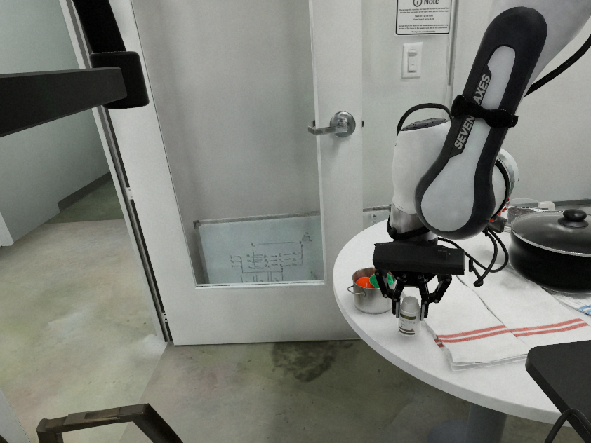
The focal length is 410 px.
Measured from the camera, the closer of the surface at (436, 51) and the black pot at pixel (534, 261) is the black pot at pixel (534, 261).
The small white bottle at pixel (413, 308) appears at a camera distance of 0.7 metres.
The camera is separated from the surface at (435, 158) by 0.6 metres.
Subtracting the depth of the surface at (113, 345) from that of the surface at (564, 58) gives -0.4 metres.
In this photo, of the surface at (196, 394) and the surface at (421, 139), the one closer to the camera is the surface at (421, 139).
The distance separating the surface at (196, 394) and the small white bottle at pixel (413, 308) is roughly 1.2 metres.
